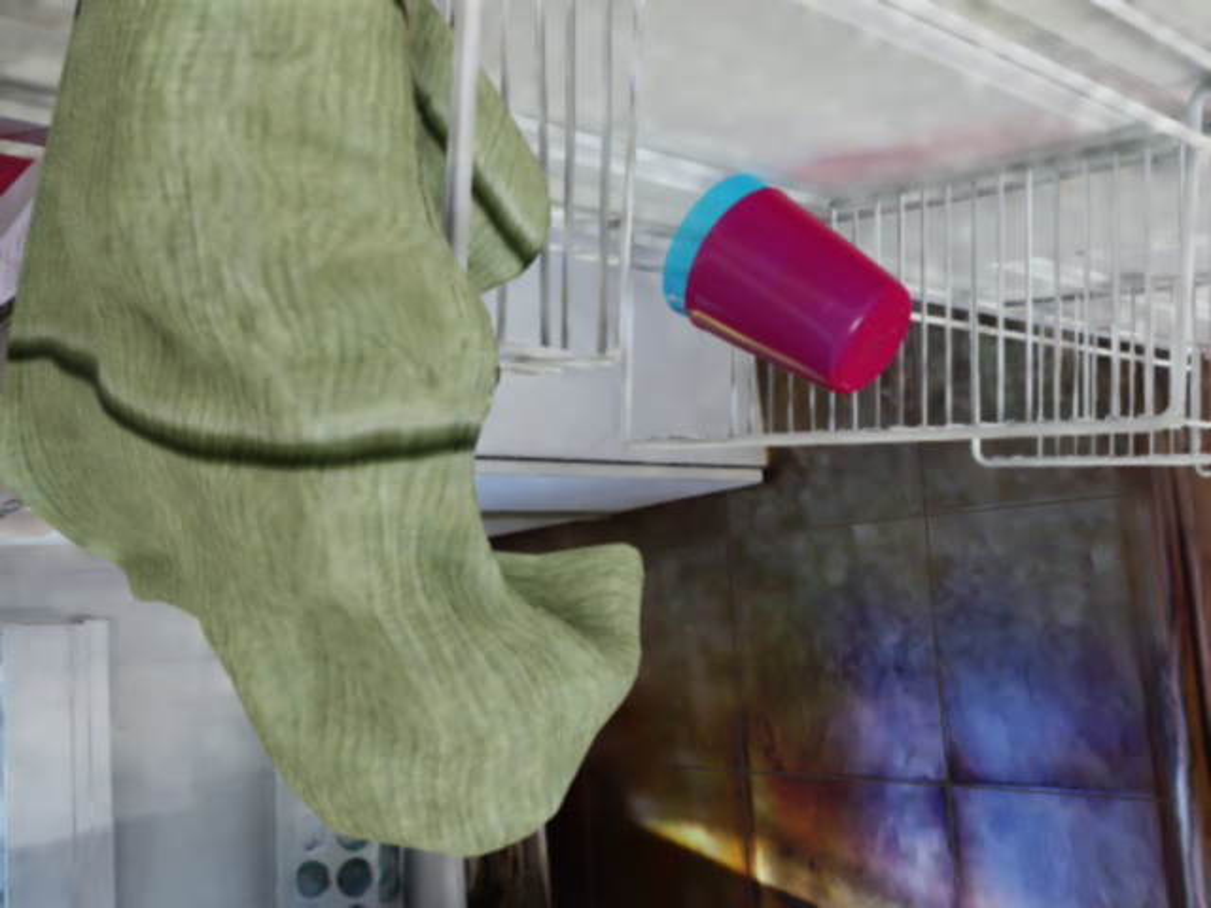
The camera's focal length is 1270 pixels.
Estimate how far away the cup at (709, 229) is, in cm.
60.5
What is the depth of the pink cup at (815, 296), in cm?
58.4
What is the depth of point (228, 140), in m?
0.205
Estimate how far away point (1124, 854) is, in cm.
128.3
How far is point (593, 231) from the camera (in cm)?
70.3
